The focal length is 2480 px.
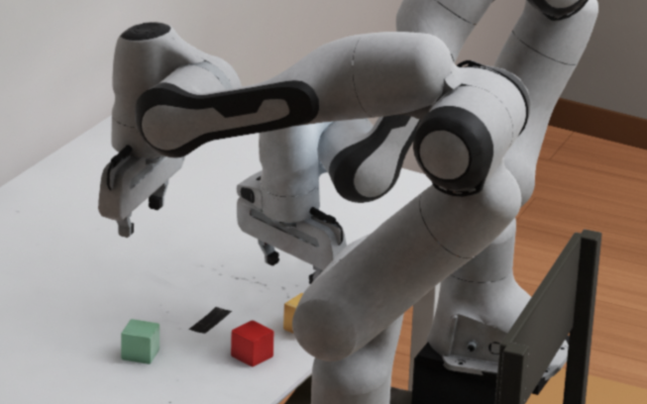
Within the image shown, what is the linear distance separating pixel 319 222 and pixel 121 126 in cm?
43.6

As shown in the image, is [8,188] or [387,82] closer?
[387,82]

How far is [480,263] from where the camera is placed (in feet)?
12.55

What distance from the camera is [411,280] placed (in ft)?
10.76

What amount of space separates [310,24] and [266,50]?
188 millimetres

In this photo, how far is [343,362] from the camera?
3.41 meters

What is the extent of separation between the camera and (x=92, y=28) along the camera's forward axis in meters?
4.39

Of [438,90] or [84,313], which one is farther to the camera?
[84,313]

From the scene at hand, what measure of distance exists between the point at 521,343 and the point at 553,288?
15.5 cm

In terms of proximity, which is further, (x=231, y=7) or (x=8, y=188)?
(x=231, y=7)

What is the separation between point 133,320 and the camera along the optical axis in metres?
3.76

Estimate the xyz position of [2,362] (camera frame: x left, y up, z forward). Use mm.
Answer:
(484, -243, 3721)

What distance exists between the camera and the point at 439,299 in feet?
12.82

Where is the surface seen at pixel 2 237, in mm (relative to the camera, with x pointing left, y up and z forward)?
(531, -58, 4083)

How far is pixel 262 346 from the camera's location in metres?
3.73

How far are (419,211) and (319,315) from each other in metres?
0.19

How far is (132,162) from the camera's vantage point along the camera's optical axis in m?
3.39
